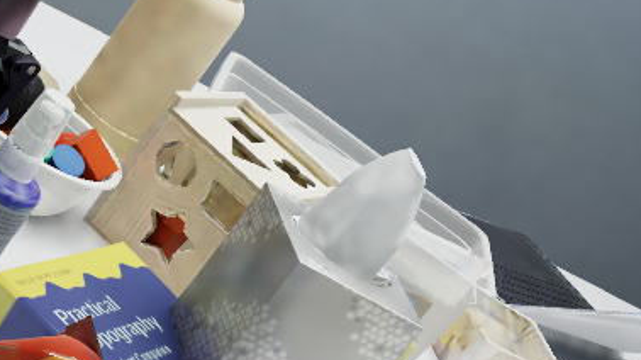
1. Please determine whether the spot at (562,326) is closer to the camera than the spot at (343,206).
no
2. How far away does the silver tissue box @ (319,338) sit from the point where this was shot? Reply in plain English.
1063 mm from the camera.
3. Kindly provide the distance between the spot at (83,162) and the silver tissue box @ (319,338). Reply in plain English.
About 279 mm.
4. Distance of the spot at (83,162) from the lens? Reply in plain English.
The depth is 1226 mm.
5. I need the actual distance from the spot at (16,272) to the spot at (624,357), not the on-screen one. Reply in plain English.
About 1235 mm, straight-line.
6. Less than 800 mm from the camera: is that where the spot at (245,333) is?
no
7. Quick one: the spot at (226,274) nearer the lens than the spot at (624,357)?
yes
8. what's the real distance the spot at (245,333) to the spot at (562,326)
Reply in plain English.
~944 mm
